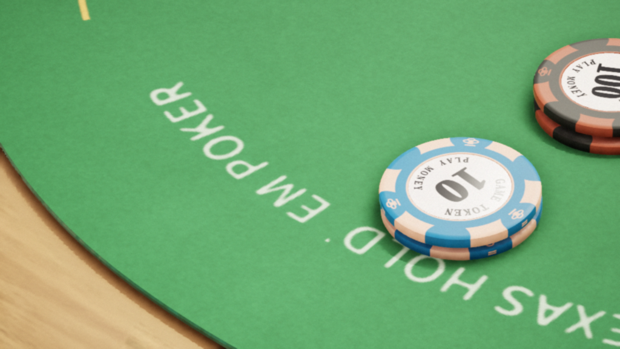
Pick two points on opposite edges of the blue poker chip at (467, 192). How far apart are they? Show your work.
Real size ≈ 4.0 cm
Edge pixels: (379, 192), (541, 192)
Size in pixels = 541 − 379 = 162 px
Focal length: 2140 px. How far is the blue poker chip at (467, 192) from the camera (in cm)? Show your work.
Distance = focal length × real size ÷ size in pixels = 2140 × 4.0 ÷ 162 = 52.8 cm
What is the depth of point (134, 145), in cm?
55.4
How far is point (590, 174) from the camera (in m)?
0.535
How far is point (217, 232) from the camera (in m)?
0.525
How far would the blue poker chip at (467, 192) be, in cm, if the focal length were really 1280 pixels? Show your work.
Distance = focal length × real size ÷ size in pixels = 1280 × 4.0 ÷ 162 = 31.6 cm
